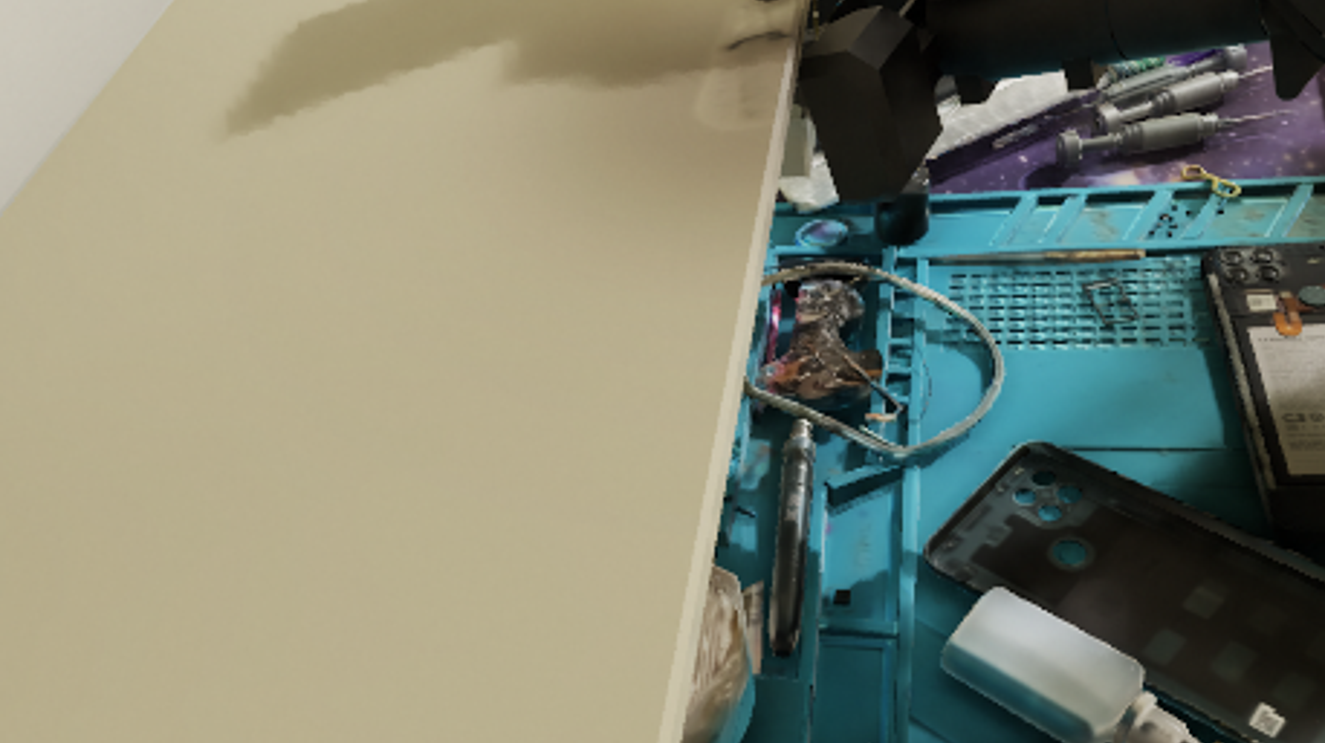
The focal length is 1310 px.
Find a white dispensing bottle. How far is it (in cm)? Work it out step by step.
Pixel: (1068, 683)
Endpoints: (1016, 713), (1070, 624)
Apparent size = √((1070 − 1016)² + (713 − 624)²) = 104 px
Real size ≈ 3.7 cm
Depth = focal length × real size ÷ apparent size = 1310 × 3.7 ÷ 104 = 46.6 cm
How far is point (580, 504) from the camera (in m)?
0.311
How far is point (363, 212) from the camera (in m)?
0.423
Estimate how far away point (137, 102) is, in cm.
51.6
